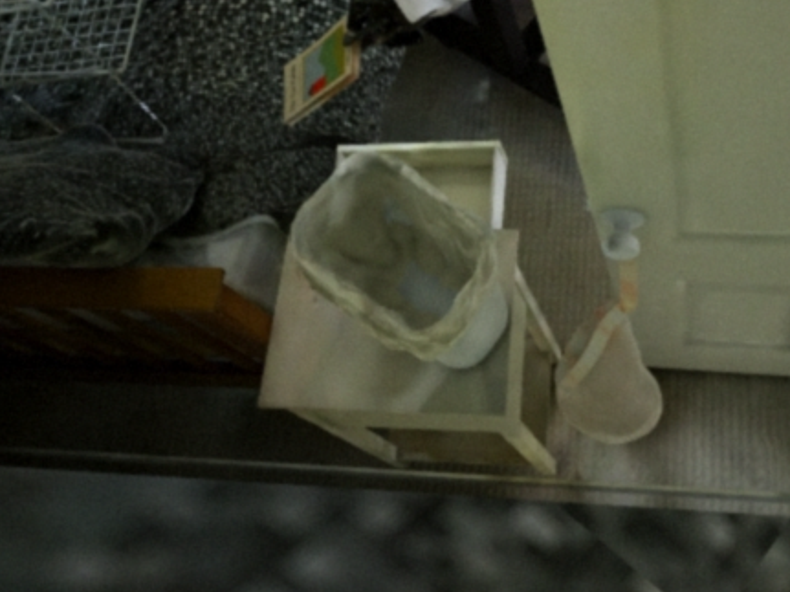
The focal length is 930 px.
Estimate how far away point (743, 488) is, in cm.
189.8
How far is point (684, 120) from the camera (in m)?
1.08
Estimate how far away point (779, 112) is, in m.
1.03
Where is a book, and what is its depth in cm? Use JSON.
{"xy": [316, 83], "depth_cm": 145.6}
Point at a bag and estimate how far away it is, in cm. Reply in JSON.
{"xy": [585, 371], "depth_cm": 158.3}
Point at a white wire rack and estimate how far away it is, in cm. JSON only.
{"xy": [63, 76], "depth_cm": 157.5}
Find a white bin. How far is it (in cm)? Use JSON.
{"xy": [426, 296], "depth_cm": 148.9}
